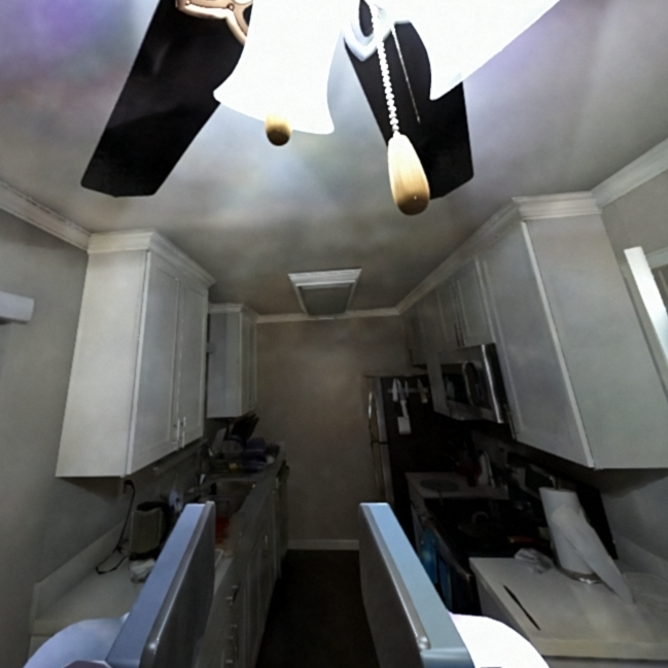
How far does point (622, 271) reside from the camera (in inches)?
58.51

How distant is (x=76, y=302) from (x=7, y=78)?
40.77 inches

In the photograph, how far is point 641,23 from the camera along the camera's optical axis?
668 mm

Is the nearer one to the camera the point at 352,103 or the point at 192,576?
the point at 192,576

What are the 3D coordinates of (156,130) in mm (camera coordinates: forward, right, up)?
(436, -306, 355)

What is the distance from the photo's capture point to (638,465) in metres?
1.450

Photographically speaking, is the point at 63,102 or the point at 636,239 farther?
the point at 636,239

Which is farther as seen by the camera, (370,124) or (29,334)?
(29,334)

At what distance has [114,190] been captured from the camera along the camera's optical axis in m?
0.566

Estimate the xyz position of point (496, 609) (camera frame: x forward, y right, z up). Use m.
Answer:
(1.656, 0.575, -0.990)

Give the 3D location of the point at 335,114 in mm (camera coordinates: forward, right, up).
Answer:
(795, -11, 642)

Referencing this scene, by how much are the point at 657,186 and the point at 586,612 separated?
1525 mm

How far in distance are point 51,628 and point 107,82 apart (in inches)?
73.01

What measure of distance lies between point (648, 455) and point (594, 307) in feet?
1.752

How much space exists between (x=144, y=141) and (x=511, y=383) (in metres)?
1.890

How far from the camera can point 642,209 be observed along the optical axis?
4.393 feet

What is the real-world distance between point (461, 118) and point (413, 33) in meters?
0.210

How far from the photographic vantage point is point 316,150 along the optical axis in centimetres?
93.9

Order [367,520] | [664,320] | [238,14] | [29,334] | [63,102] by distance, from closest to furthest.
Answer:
[367,520] → [238,14] → [63,102] → [664,320] → [29,334]

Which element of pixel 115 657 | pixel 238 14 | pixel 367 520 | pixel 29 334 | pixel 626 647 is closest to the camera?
pixel 115 657

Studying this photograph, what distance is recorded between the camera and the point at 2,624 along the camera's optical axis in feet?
3.848

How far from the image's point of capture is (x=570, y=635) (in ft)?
4.611

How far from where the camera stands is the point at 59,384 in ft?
4.251
